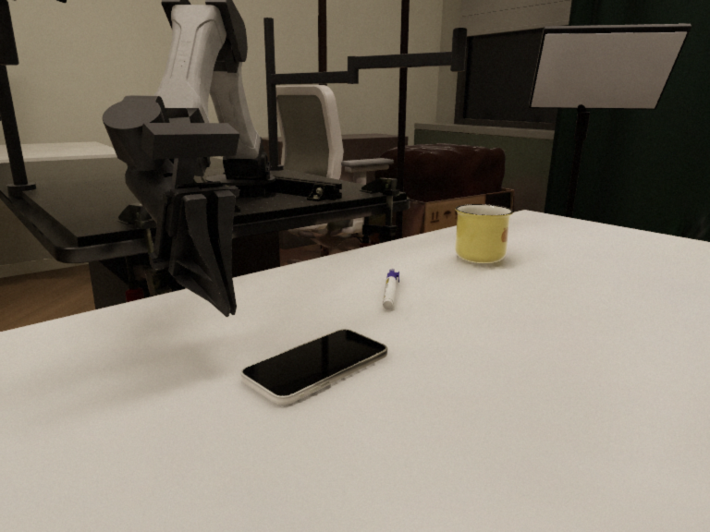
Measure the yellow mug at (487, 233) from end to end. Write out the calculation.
Actual size ≈ 8.7 cm
Opposite edges: (455, 233), (508, 233)
Size in the image = 508 − 455 = 53 px
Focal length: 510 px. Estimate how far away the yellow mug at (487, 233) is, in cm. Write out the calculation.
Depth = focal length × actual size ÷ size in the image = 510 × 8.7 ÷ 53 = 83.7 cm
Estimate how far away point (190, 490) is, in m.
0.36
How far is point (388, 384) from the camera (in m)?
0.50
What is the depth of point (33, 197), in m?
0.99
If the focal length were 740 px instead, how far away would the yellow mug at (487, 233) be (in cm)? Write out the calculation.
Depth = focal length × actual size ÷ size in the image = 740 × 8.7 ÷ 53 = 121.5 cm
